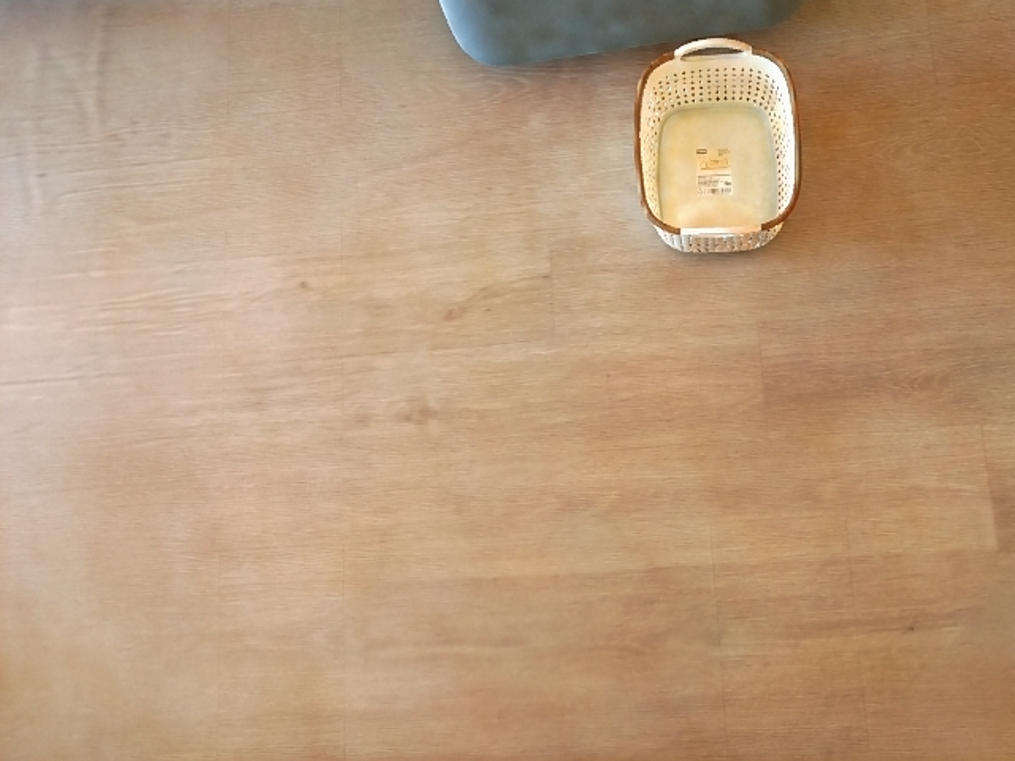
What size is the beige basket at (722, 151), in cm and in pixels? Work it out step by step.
Actual size ≈ 31.3 cm
Edges: (717, 38), (717, 252)
Size in pixels = 252 - 38 = 214 px
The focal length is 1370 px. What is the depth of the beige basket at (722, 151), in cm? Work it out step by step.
Distance from the camera = focal length × actual size / size in pixels = 1370 × 31.3 / 214 = 200.4 cm
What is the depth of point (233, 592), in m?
2.078
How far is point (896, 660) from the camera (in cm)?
191.9
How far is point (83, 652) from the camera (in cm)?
208.8
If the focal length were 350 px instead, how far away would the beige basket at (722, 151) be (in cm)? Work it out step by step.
Distance from the camera = focal length × actual size / size in pixels = 350 × 31.3 / 214 = 51.2 cm
